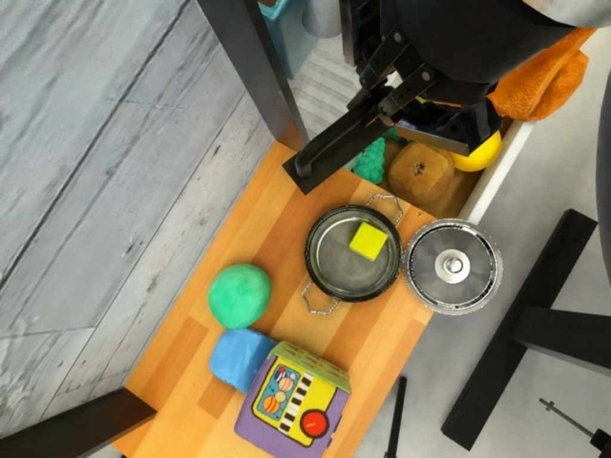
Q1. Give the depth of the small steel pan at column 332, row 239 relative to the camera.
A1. The depth is 42.4 centimeters.

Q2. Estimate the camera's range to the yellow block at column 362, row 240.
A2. I'd say 38.8 centimeters.

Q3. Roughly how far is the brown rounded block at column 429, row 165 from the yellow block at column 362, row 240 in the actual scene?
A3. ~14.3 centimeters

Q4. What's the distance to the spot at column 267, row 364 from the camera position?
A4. Looks like 33.5 centimeters.

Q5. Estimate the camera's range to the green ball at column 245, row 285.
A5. That's 37.4 centimeters.

